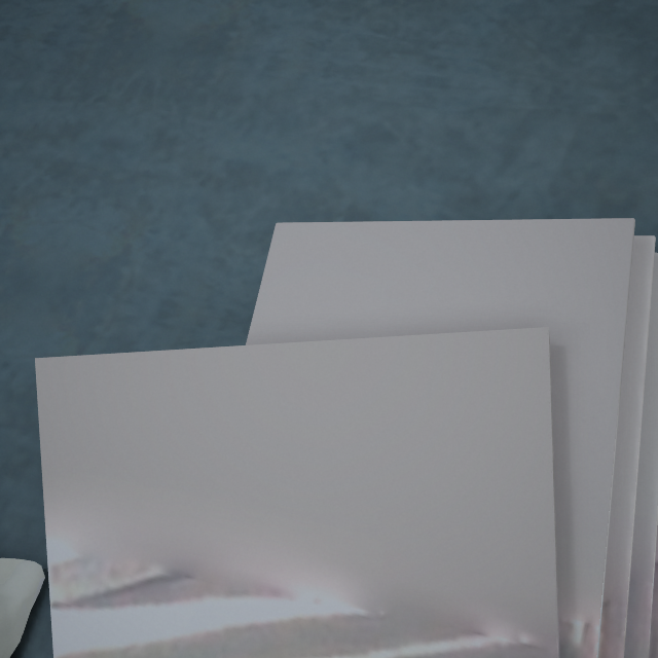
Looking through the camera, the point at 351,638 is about 363 millimetres away.
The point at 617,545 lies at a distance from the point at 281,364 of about 115 millimetres.
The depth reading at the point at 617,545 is 383 millimetres.
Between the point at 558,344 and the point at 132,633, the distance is 154 millimetres.
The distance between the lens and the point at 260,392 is 410 millimetres.
